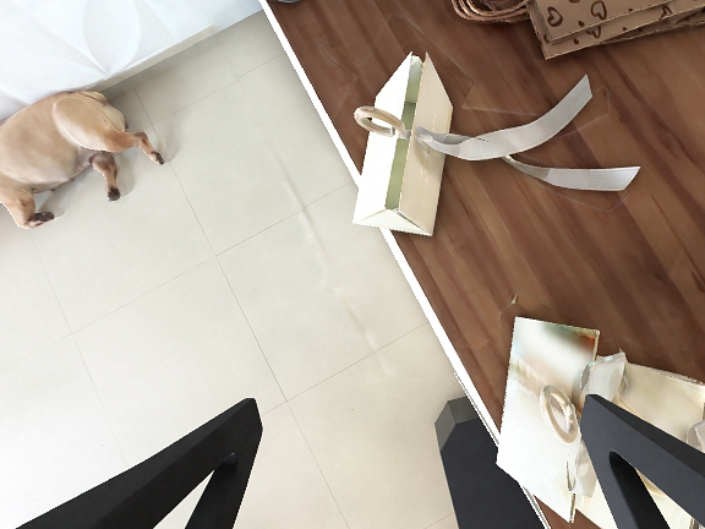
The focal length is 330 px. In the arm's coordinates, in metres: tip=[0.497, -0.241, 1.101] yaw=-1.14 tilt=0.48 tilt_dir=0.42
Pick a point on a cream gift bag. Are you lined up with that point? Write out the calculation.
Cream gift bag: at (558, 376)
Where the gripper would land: (412, 308)
Gap right in the image: about 0.108 m
Gap up in the image: about -0.026 m
Image right, in the arm's axes = (cos(yaw), sin(yaw)) = (cos(-1.14), sin(-1.14)) = (0.418, -0.909)
Image up, in the arm's axes = (-sin(yaw), cos(yaw)) = (0.909, 0.418)
Move = gap right * image right + gap up * image up = 0.108 * (0.418, -0.909) + (-0.026) * (0.909, 0.418) = (0.022, -0.109) m
Target = tip + move = (0.497, -0.241) + (0.022, -0.109) = (0.519, -0.350) m
Distance to move = sqrt(0.022^2 + (-0.109)^2) = 0.111 m
Lined up (within 0.02 m)? 0.111 >= 0.02, so no
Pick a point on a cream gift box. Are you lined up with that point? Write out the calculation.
Cream gift box: at (386, 180)
Where the gripper would land: (412, 308)
Gap right in the image: about -0.018 m
Gap up in the image: about 0.125 m
Image right, in the arm's axes = (cos(yaw), sin(yaw)) = (cos(-1.14), sin(-1.14)) = (0.418, -0.909)
Image up, in the arm's axes = (-sin(yaw), cos(yaw)) = (0.909, 0.418)
Move = gap right * image right + gap up * image up = -0.018 * (0.418, -0.909) + 0.125 * (0.909, 0.418) = (0.106, 0.069) m
Target = tip + move = (0.497, -0.241) + (0.106, 0.069) = (0.603, -0.172) m
Distance to move = sqrt(0.106^2 + 0.069^2) = 0.126 m
Lined up (within 0.02 m)? 0.126 >= 0.02, so no
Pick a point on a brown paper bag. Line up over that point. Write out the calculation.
Brown paper bag: at (656, 11)
Where the gripper would land: (412, 308)
Gap right in the image: about 0.237 m
Gap up in the image: about 0.297 m
Image right, in the arm's axes = (cos(yaw), sin(yaw)) = (cos(-1.14), sin(-1.14)) = (0.418, -0.909)
Image up, in the arm's axes = (-sin(yaw), cos(yaw)) = (0.909, 0.418)
Move = gap right * image right + gap up * image up = 0.237 * (0.418, -0.909) + 0.297 * (0.909, 0.418) = (0.369, -0.091) m
Target = tip + move = (0.497, -0.241) + (0.369, -0.091) = (0.866, -0.332) m
Distance to move = sqrt(0.369^2 + (-0.091)^2) = 0.380 m
Lined up before moving (within 0.02 m)? 0.380 >= 0.02, so no
